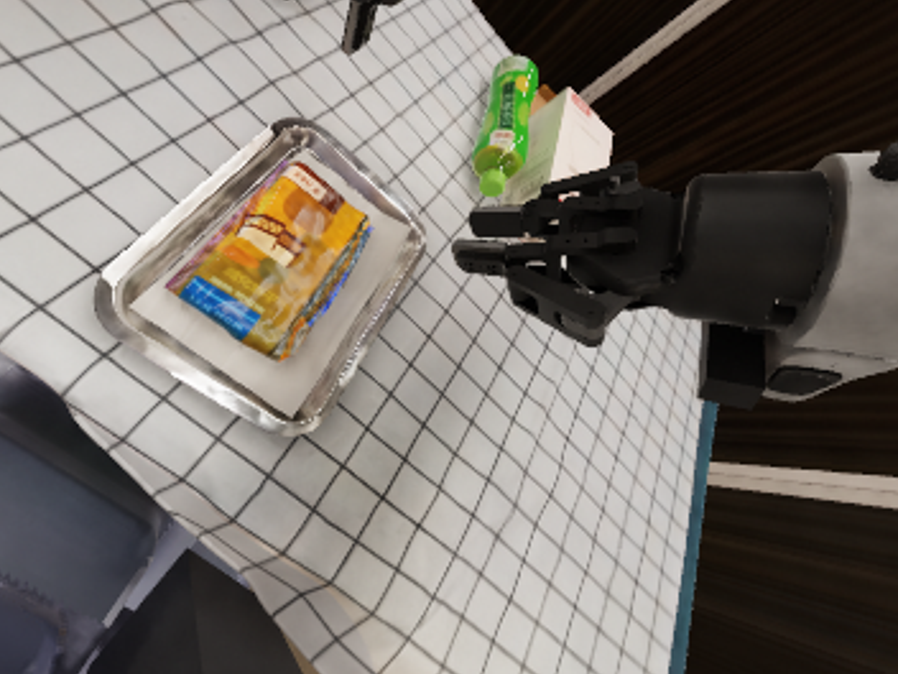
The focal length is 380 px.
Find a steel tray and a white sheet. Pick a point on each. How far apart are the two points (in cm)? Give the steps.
Steel tray: at (182, 233), depth ≈ 29.2 cm
White sheet: at (297, 381), depth ≈ 31.0 cm
Difference in the image plane ≈ 14.3 cm
Depth difference = 31.0 - 29.2 = 1.8 cm
Total distance = √(difference in the image plane² + depth difference²) = √(14.3² + 1.8²) = 14.4 cm
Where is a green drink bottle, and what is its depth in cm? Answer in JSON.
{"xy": [511, 118], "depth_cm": 47.4}
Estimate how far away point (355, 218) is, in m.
0.36
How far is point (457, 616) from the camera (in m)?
0.35
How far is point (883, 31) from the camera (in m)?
0.65
